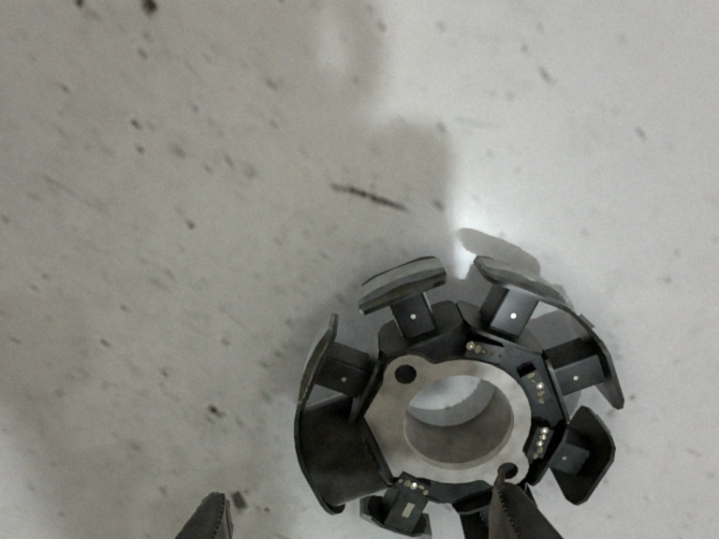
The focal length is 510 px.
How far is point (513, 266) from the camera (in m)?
0.130
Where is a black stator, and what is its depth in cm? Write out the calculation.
Pixel: (371, 440)
Opposite edges: (298, 397), (623, 397)
Apparent size = 623 - 298 = 325 px
Physical size ≈ 8.3 cm
Depth = focal length * physical size / apparent size = 510 * 8.3 / 325 = 13.0 cm
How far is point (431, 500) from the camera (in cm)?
14.4
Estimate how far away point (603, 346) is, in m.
0.123
